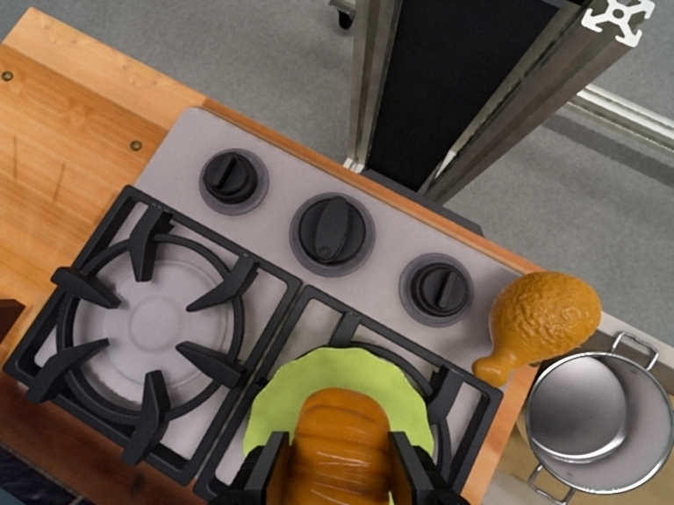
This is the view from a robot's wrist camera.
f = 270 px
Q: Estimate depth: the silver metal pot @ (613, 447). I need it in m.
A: It's 0.232 m away.
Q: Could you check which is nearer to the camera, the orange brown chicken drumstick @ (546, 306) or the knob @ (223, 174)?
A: The orange brown chicken drumstick, by the look of it.
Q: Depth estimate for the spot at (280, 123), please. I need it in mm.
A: Depth: 850 mm.
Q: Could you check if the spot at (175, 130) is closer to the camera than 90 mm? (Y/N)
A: N
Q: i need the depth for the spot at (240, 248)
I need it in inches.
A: Depth: 7.5 in.
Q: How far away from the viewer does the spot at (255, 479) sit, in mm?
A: It's about 83 mm away.
